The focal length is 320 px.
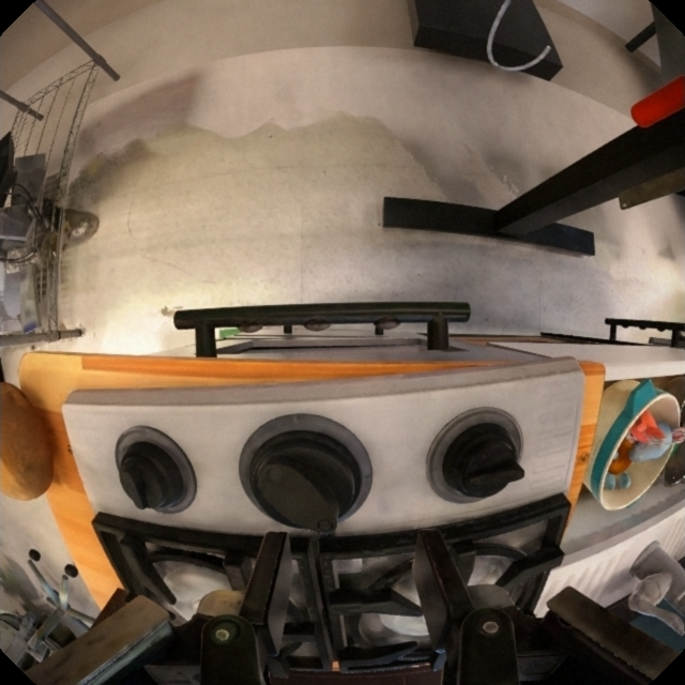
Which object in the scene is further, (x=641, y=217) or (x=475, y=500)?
(x=641, y=217)

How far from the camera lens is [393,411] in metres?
0.130

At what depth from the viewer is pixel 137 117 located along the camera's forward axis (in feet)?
2.127

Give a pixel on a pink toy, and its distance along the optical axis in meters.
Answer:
[637, 432], 0.180 meters

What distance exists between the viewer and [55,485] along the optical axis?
152mm

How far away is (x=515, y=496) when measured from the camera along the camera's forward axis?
13.5 cm

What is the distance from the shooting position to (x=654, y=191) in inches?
5.71

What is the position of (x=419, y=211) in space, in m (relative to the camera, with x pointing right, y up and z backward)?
(0.171, 0.293, -0.653)

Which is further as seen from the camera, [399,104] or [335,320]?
[399,104]

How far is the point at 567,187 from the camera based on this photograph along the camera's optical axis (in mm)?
369

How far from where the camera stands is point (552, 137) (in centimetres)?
66.7

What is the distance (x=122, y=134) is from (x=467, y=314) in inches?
42.34

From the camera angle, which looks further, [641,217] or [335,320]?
[641,217]

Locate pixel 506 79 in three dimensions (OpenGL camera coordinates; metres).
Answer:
(0.509, 0.815, -0.646)

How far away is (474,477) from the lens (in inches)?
4.44

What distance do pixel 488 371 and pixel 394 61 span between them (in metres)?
0.964

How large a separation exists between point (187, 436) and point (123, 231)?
2.759ft

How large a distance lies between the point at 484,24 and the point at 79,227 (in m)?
1.308
